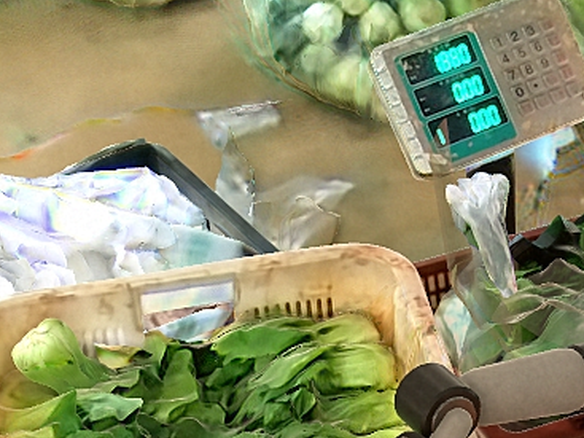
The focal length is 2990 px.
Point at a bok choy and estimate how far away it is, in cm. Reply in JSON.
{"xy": [373, 363], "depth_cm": 305.9}
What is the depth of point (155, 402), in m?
3.069
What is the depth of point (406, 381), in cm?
274.3
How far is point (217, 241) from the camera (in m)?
3.296
